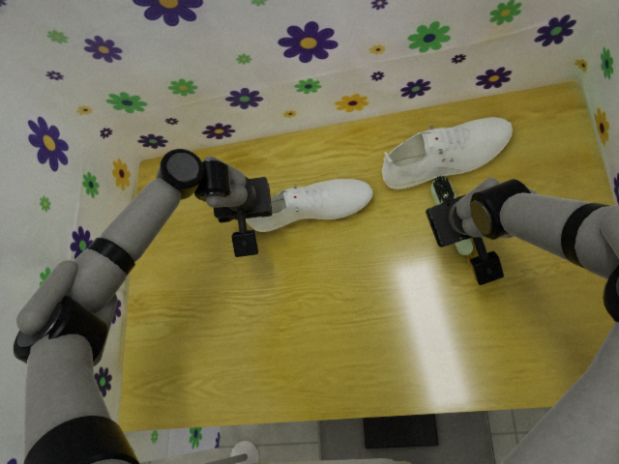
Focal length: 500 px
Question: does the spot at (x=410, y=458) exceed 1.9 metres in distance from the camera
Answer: no

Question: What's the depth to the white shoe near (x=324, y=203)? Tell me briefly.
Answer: 0.967 metres from the camera.

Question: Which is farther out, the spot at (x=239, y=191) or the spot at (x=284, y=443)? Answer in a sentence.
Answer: I'd go with the spot at (x=284, y=443).

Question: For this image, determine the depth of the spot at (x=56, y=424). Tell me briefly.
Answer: 0.456 metres or so.

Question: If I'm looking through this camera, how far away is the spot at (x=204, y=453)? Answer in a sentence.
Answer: The spot at (x=204, y=453) sits about 1.677 metres away.

